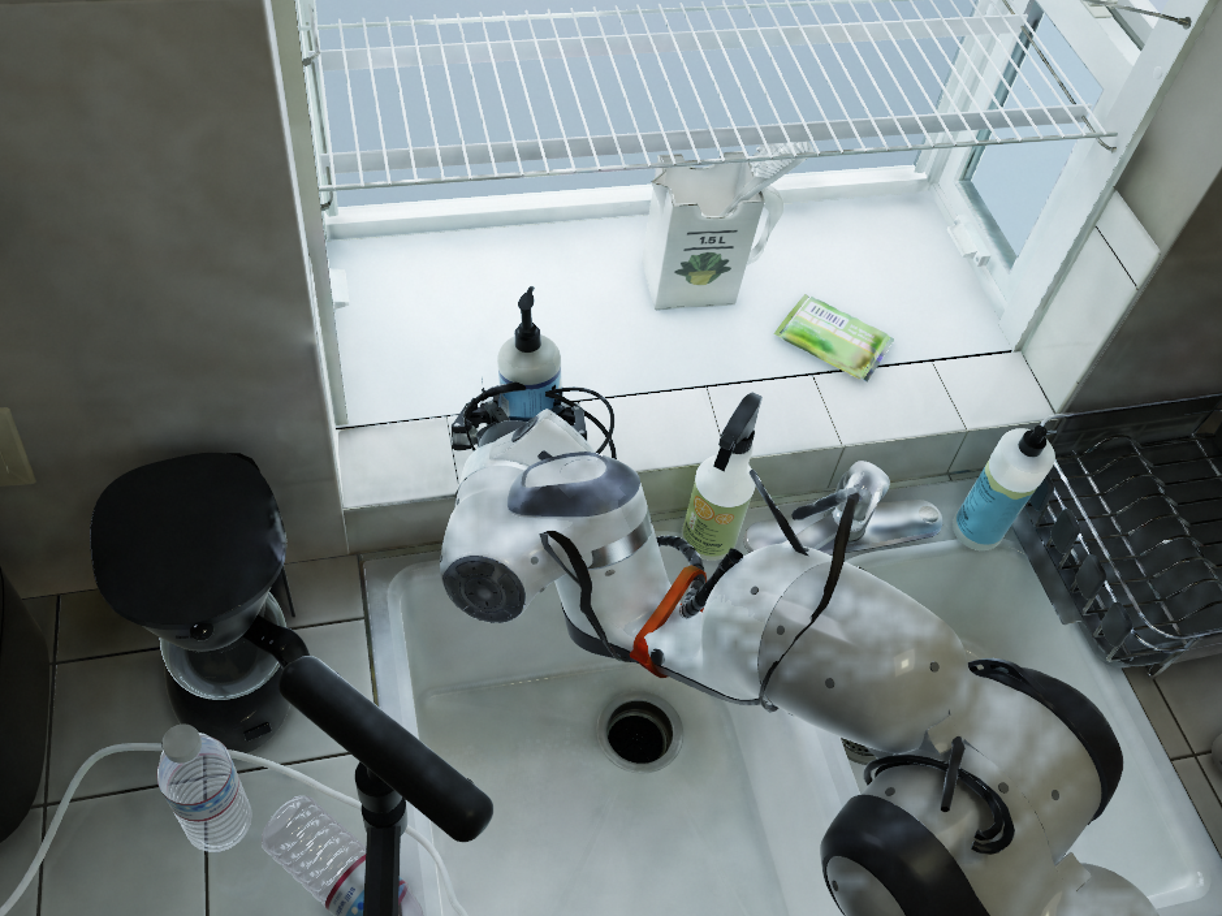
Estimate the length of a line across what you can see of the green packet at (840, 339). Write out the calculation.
Physical span ≈ 13.1 cm
Edge pixels: (788, 312), (881, 360)
Apparent span = √((881 - 788)² + (360 - 312)²) = 105 px
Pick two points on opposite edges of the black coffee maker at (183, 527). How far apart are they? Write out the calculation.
Physical span ≈ 18.3 cm
Edge pixels: (168, 459), (211, 650)
Apparent span = √((211 - 168)² + (650 - 459)²) = 196 px
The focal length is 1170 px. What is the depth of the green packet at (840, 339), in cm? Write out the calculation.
Distance = focal length · physical span / apparent span = 1170 · 13.1 / 105 = 146.0 cm
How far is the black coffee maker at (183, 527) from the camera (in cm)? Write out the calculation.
Distance = focal length · physical span / apparent span = 1170 · 18.3 / 196 = 109.2 cm
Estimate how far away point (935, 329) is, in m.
1.51
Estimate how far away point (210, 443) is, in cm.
111.7
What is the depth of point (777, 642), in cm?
75.8
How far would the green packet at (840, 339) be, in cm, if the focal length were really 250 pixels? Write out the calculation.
Distance = focal length · physical span / apparent span = 250 · 13.1 / 105 = 31.2 cm
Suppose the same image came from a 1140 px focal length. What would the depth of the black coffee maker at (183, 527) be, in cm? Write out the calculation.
Distance = focal length · physical span / apparent span = 1140 · 18.3 / 196 = 106.4 cm
